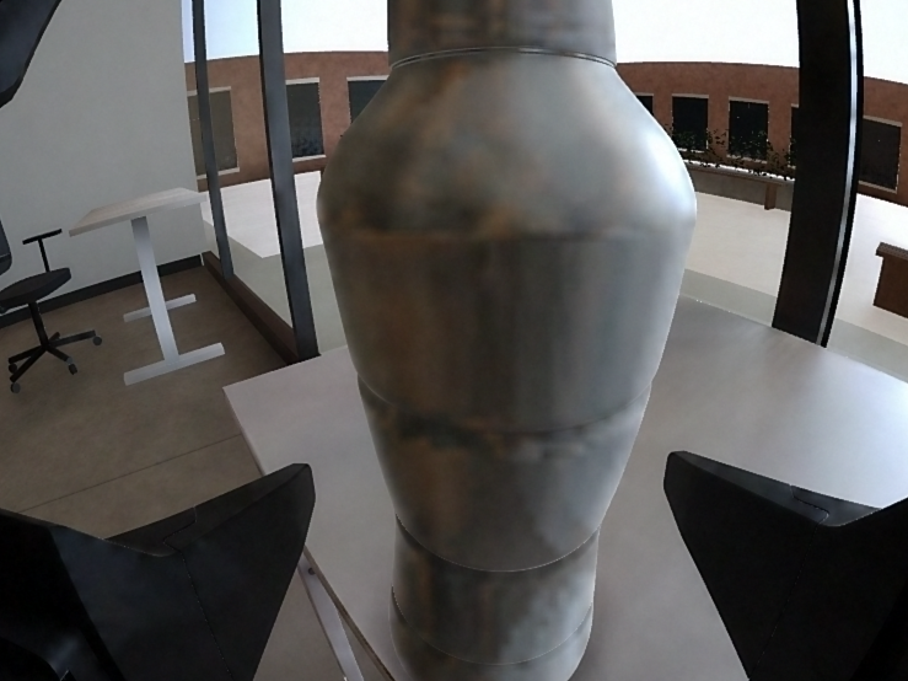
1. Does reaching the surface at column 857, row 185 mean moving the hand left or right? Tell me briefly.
The surface at column 857, row 185? right.
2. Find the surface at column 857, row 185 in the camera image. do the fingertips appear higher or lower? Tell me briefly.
In the camera image, the fingertips appear lower than the surface at column 857, row 185.
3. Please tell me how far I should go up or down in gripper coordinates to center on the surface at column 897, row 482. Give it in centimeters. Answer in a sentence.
For the arm to point straight at the surface at column 897, row 482, its up/down shift in the gripper frame is 5.3 centimetres down.
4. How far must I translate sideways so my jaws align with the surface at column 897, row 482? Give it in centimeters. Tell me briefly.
Estimate: 23.6 centimetres to the right.
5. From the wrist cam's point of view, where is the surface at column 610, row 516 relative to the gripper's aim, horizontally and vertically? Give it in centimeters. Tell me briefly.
About 5.9 centimetres to the right and 5.7 centimetres down.
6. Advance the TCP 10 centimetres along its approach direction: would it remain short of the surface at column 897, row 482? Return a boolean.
false
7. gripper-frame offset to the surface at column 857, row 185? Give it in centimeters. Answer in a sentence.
The hand-frame displacement from the fingertips to the surface at column 857, row 185 is 34.7 centimetres to the right, 12.9 centimetres up and 22.8 centimetres forward.
